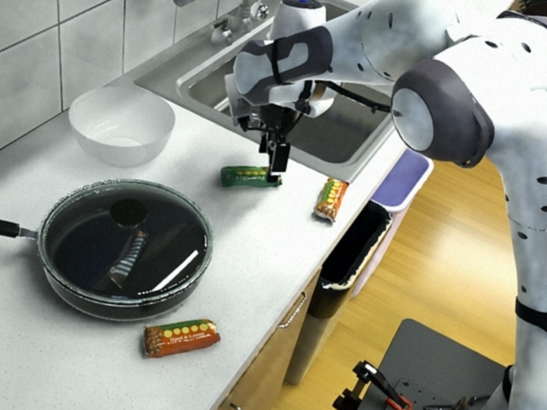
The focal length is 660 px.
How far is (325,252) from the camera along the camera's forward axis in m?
1.20

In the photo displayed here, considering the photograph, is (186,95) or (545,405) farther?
(186,95)

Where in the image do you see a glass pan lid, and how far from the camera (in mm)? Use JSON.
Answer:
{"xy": [166, 232], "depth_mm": 1039}

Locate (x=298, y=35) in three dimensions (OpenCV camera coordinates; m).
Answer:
(0.033, -0.224, 0.874)

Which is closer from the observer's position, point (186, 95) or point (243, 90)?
point (243, 90)

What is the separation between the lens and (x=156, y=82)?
4.942 feet

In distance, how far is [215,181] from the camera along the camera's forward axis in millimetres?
1289

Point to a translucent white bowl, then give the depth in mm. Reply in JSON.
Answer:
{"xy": [101, 122], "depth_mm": 1330}

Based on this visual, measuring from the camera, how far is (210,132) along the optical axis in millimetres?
1409

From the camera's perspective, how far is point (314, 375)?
203.3 centimetres

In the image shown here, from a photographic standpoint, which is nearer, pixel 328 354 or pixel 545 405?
pixel 545 405

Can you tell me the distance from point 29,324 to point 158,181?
1.290 feet

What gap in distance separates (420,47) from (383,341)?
1601mm

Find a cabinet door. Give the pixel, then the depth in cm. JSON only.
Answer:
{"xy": [259, 396], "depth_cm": 149.0}

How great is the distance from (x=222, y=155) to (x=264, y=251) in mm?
278

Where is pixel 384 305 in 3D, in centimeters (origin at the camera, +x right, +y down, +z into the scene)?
(38.6, 34.9, 230.4)

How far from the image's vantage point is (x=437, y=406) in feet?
3.53

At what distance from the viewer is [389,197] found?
234.5 centimetres

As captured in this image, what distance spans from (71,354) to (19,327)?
0.300 ft

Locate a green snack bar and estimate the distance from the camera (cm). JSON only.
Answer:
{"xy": [247, 177], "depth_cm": 128.0}

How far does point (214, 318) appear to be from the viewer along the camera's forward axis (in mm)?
1041
